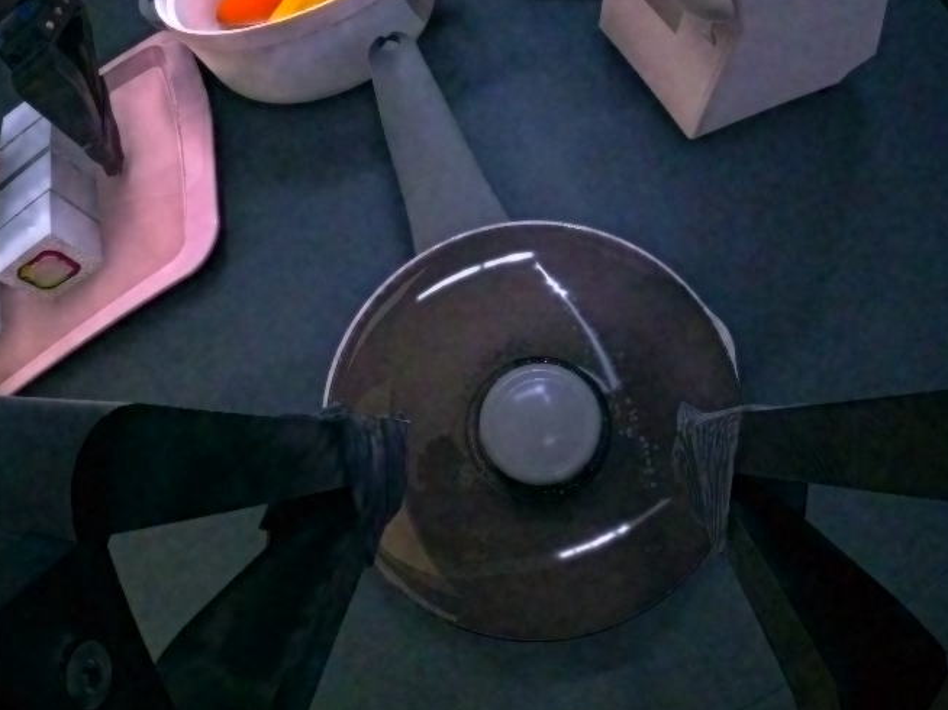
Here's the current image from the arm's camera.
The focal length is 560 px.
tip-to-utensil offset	Right by 1.6 inches / up by 3.9 inches / forward by 1.3 inches.
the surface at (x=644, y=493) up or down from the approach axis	Down.
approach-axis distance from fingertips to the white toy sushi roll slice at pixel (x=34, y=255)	2.4 inches.
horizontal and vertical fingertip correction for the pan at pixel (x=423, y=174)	Left by 1.3 inches / up by 2.2 inches.
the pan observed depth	6.2 inches.
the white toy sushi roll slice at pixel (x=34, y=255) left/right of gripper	Left.
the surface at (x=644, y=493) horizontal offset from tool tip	Right by 1.0 inches.
